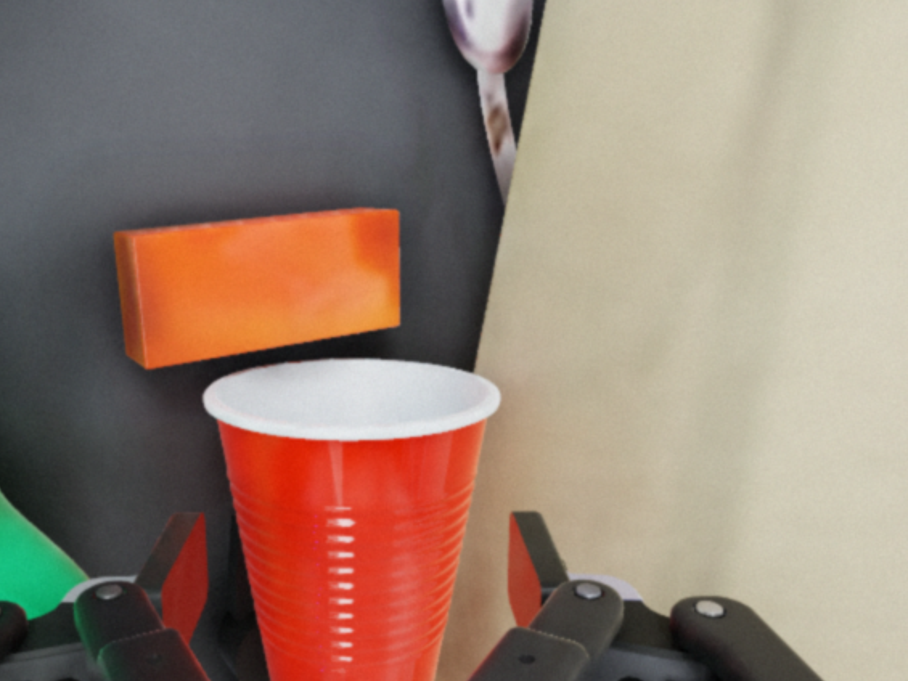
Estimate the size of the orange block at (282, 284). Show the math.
Real size ≈ 7.6 cm
Endpoints: (120, 301), (398, 273)
Apparent size = √((398 - 120)² + (301 - 273)²) = 279 px
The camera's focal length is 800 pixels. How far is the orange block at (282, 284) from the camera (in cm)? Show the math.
Depth = focal length × real size / apparent size = 800 × 7.6 / 279 = 21.8 cm
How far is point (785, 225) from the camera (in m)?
0.193
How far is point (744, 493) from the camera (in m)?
0.202
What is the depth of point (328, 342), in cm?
24.8
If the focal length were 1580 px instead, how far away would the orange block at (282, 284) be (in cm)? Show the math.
Depth = focal length × real size / apparent size = 1580 × 7.6 / 279 = 43.0 cm
